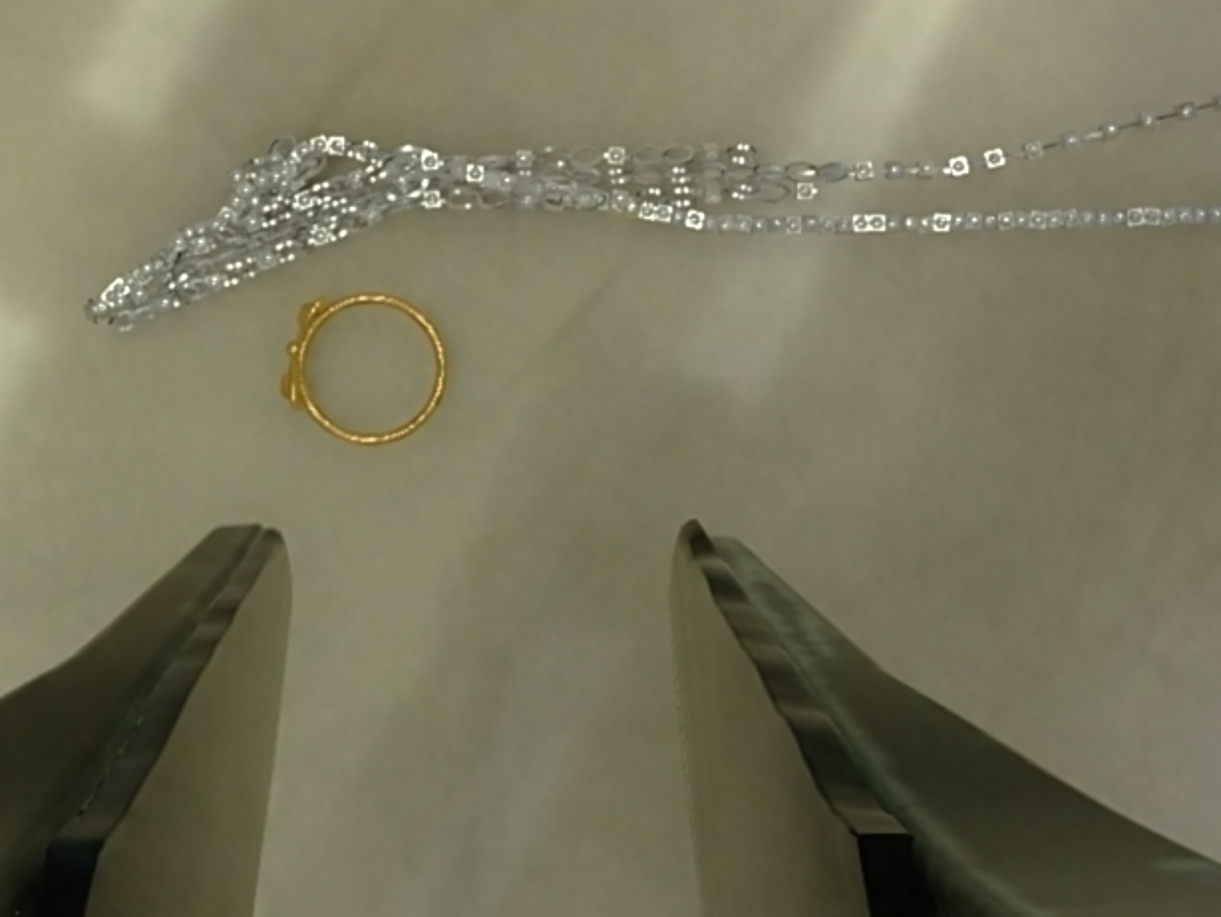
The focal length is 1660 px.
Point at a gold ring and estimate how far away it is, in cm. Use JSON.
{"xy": [307, 321], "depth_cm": 21.4}
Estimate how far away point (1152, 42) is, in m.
0.223
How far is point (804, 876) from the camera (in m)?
0.095
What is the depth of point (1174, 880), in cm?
7.5
